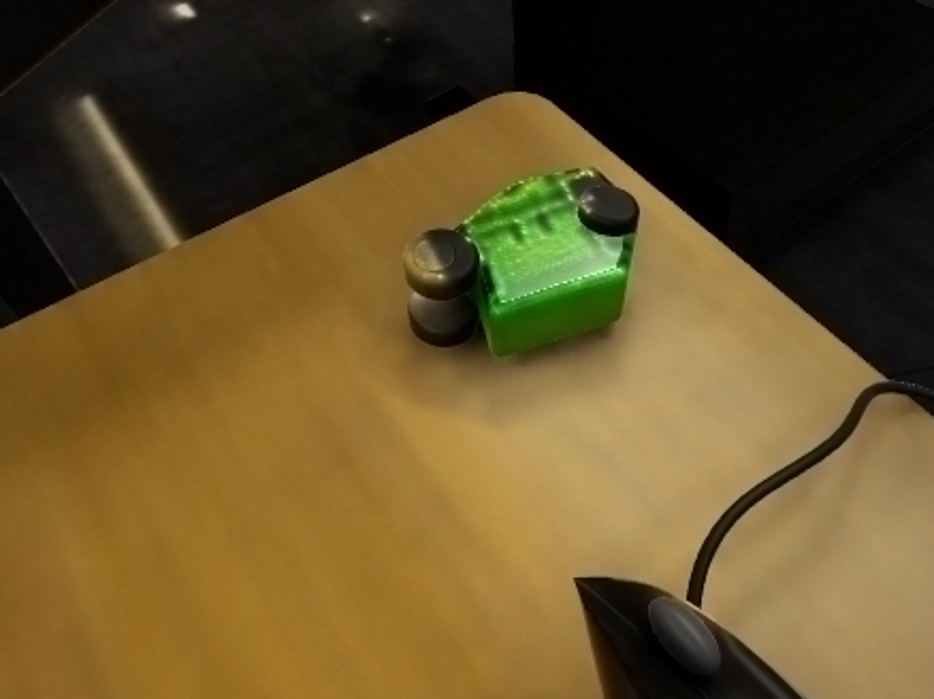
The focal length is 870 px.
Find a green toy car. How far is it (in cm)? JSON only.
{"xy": [585, 235], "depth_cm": 25.3}
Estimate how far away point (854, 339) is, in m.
1.136
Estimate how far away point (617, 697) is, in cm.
15.2
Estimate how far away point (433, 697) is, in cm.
20.4
